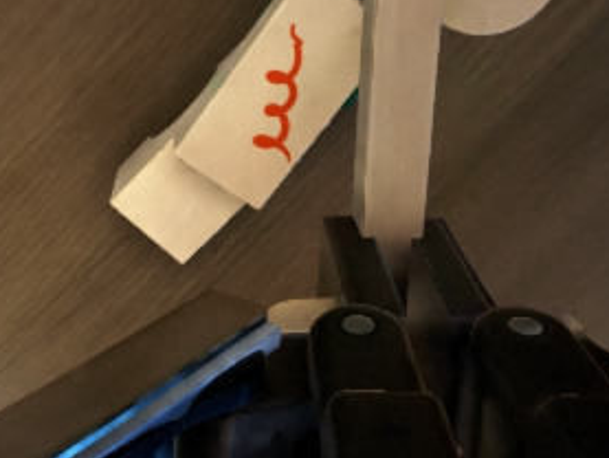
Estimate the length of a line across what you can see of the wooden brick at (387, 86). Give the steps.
Real size ≈ 1.2 cm
Edge pixels: (358, 85), (434, 90)
Size in pixels = √((434 - 358)² + (90 - 85)²) = 76 px
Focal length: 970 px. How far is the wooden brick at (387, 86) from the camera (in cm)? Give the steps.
Distance = focal length · real size / size in pixels = 970 · 1.2 / 76 = 15.3 cm
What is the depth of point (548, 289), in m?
0.32
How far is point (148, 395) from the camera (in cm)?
10.3
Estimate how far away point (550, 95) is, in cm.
29.8
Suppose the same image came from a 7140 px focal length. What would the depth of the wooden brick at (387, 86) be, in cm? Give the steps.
Distance = focal length · real size / size in pixels = 7140 · 1.2 / 76 = 112.7 cm
